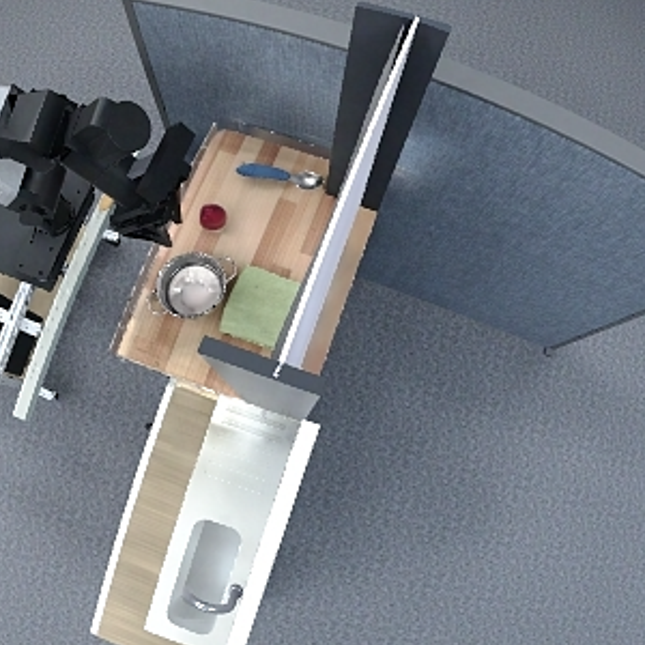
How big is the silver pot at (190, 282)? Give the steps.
True span: about 9.6 cm
Edge pixels: (187, 318), (195, 251)
Span in pixels = sqrt((195 - 187)^2 + (318 - 251)^2) = 67 px
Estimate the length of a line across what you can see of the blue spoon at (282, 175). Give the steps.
True span: about 13.5 cm
Edge pixels: (236, 169), (322, 182)
Span in pixels = sqrt((322 - 236)^2 + (182 - 169)^2) = 87 px
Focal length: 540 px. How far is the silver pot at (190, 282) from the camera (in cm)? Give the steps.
Depth = focal length * true span / span in pixels = 540 * 9.6 / 67 = 77.4 cm
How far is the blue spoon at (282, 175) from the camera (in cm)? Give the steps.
Depth = focal length * true span / span in pixels = 540 * 13.5 / 87 = 83.8 cm
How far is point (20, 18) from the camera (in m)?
1.429
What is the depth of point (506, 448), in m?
1.404
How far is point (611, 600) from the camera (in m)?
1.376
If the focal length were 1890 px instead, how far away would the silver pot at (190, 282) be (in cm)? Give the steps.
Depth = focal length * true span / span in pixels = 1890 * 9.6 / 67 = 270.8 cm
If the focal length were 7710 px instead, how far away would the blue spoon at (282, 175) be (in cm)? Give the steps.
Depth = focal length * true span / span in pixels = 7710 * 13.5 / 87 = 1196.4 cm
